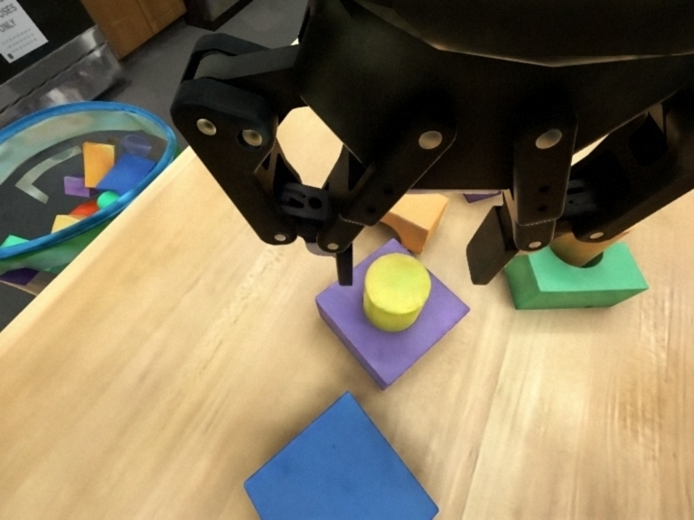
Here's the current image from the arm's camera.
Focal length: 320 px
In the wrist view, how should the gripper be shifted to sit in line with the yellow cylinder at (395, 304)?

left 6 mm, down 11 mm

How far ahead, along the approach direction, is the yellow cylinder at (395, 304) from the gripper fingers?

roughly 18 mm

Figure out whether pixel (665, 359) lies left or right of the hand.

right

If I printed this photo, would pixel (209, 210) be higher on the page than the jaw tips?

yes

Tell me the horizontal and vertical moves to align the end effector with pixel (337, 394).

left 41 mm, down 51 mm

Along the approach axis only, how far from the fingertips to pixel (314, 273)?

roughly 93 mm

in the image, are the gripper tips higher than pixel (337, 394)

yes

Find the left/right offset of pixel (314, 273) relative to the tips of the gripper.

left 62 mm

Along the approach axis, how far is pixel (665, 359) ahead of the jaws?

roughly 92 mm

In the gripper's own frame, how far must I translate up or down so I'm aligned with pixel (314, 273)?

up 46 mm

